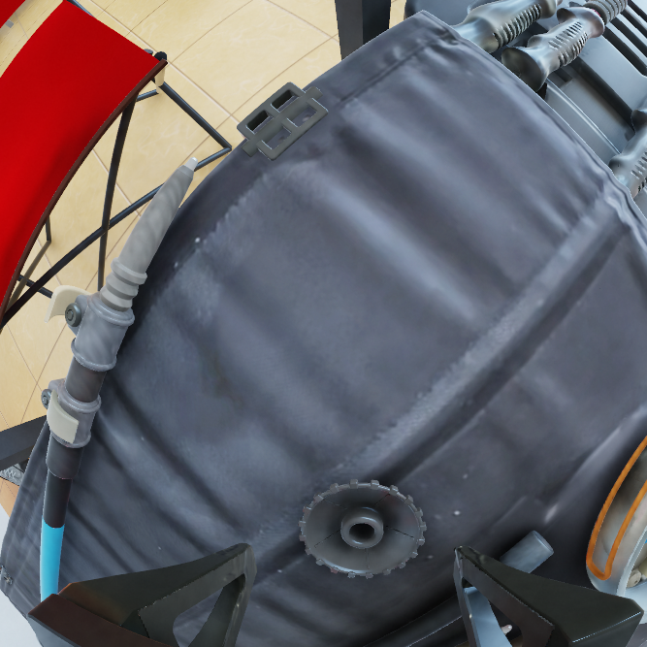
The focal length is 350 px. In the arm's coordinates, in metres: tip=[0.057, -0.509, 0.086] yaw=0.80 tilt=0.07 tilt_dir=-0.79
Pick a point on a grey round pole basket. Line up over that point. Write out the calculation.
Grey round pole basket: pixel (379, 538)
Where the gripper would land: (356, 510)
Gap right in the picture ≈ 0.010 m
Gap up in the picture ≈ -0.004 m
Picture right, in the arm's axes = (cos(yaw), sin(yaw)) = (cos(0.80), sin(0.80)) = (0.697, 0.717)
Picture up, in the arm's axes = (-sin(yaw), cos(yaw)) = (-0.717, 0.697)
Move = gap right * picture right + gap up * picture up = 0.010 * (0.697, 0.717) + (-0.004) * (-0.717, 0.697) = (0.010, 0.004) m
New position = tip + move = (0.057, -0.509) + (0.010, 0.004) = (0.067, -0.505) m
Length of the move = sqrt(0.010^2 + 0.004^2) = 0.011 m
Lined up to begin with (within 0.02 m)? 0.011 < 0.02, so yes
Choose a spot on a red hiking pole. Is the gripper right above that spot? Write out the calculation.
Red hiking pole: pixel (499, 29)
Where the gripper would land: (356, 510)
Gap right in the picture ≈ 0.096 m
Gap up in the picture ≈ 0.286 m
Picture right, in the arm's axes = (cos(yaw), sin(yaw)) = (cos(0.80), sin(0.80)) = (0.697, 0.717)
Picture up, in the arm's axes = (-sin(yaw), cos(yaw)) = (-0.717, 0.697)
Move = gap right * picture right + gap up * picture up = 0.096 * (0.697, 0.717) + 0.286 * (-0.717, 0.697) = (-0.138, 0.268) m
New position = tip + move = (0.057, -0.509) + (-0.138, 0.268) = (-0.081, -0.241) m
Length of the move = sqrt((-0.138)^2 + 0.268^2) = 0.301 m
Lined up (within 0.02 m)? 0.301 >= 0.02, so no
